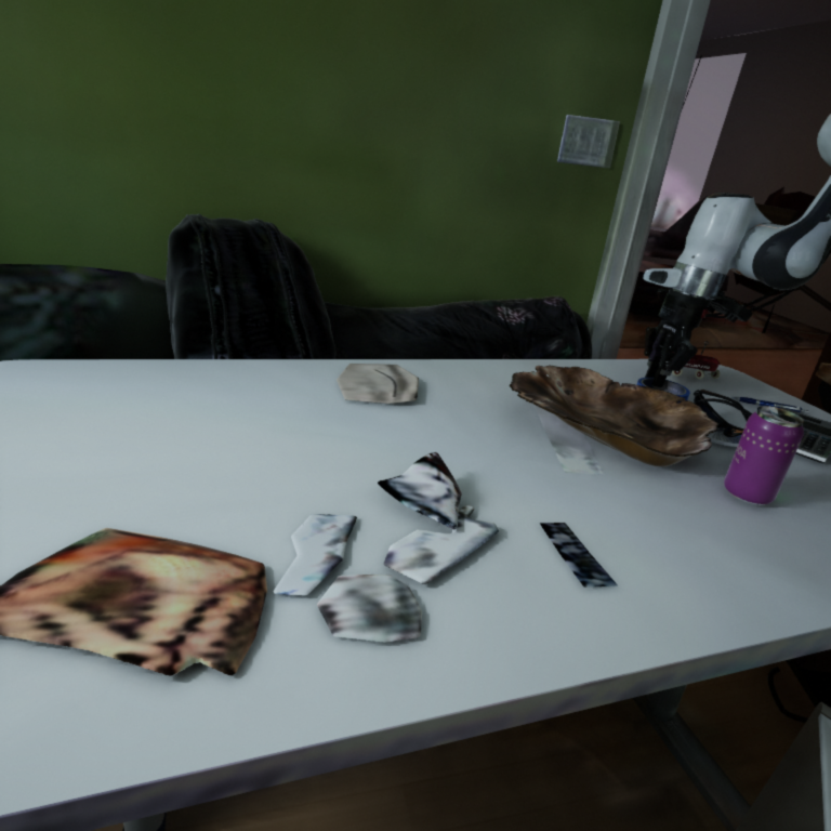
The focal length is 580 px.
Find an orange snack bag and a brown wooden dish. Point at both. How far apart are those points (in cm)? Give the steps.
Orange snack bag: pixel (155, 610), depth ≈ 47.8 cm
Brown wooden dish: pixel (627, 407), depth ≈ 97.5 cm
Offset in the image plane ≈ 59.5 cm
Depth offset = 97.5 − 47.8 = 49.7 cm
Distance = √(offset in the image plane² + depth offset²) = √(59.5² + 49.7²) = 77.5 cm
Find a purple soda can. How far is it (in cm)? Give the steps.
Pixel: (776, 430)
Edges: (744, 500), (783, 409)
Span in pixels = √((783 − 744)² + (500 − 409)²) = 99 px
True span ≈ 13.3 cm
Depth = focal length × true span ÷ span in pixels = 580 × 13.3 ÷ 99 = 77.9 cm
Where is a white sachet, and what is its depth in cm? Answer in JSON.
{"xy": [315, 561], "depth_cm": 57.0}
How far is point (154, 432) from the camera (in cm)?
77.5
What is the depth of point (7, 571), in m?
0.520
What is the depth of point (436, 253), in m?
1.684
